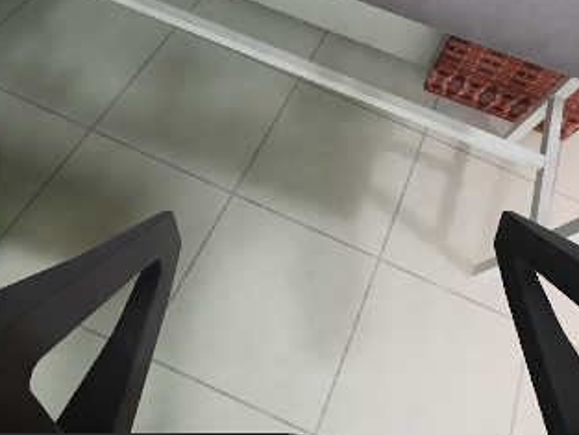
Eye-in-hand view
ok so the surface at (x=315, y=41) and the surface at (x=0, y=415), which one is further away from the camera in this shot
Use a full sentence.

Between the surface at (x=315, y=41) and the surface at (x=0, y=415), the greater distance from the camera belongs to the surface at (x=315, y=41).

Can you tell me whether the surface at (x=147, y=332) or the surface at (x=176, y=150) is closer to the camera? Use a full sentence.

Out of the surface at (x=147, y=332) and the surface at (x=176, y=150), closest to the camera is the surface at (x=147, y=332).

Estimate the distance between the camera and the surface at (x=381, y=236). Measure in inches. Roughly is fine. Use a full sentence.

The surface at (x=381, y=236) lies at roughly 40 in from the camera.

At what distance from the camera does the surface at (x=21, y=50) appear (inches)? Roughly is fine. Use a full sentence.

The range from the camera to the surface at (x=21, y=50) is 45 in.

